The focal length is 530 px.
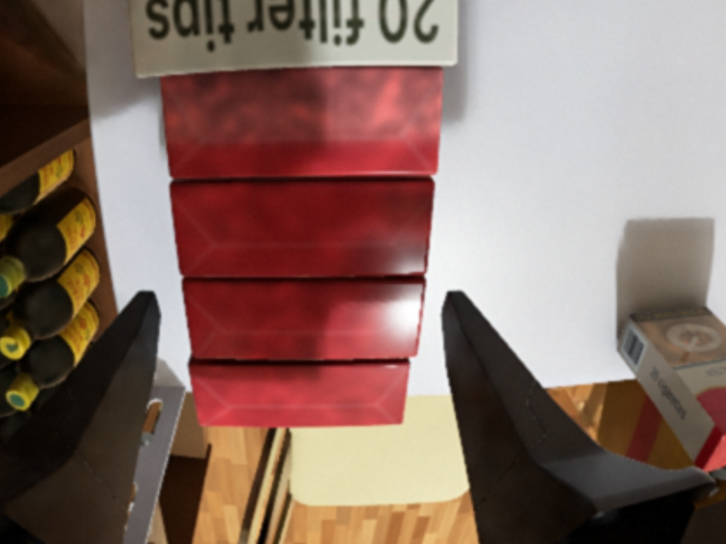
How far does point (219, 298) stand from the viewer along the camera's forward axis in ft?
0.382

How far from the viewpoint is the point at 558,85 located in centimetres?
18.6

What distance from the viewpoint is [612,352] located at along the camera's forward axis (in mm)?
254

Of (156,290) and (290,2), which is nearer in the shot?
(290,2)

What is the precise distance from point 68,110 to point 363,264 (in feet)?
1.553

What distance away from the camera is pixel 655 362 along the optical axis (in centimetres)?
21.7

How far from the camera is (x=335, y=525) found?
1.746m

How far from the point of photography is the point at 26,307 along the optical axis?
1.440 feet

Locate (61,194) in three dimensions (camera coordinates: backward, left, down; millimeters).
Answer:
(-486, 313, -76)

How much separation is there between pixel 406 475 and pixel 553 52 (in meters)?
0.976

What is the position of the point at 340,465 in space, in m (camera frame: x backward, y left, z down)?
(-0.990, 0.038, 0.377)

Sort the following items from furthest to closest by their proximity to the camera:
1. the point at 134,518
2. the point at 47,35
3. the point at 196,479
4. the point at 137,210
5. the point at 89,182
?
the point at 196,479
the point at 89,182
the point at 47,35
the point at 137,210
the point at 134,518

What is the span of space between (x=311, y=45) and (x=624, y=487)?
0.292ft

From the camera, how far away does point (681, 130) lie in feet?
0.654

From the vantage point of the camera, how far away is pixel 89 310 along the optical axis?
1.862 ft

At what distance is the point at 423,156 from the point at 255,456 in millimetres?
1582

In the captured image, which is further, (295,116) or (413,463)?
(413,463)
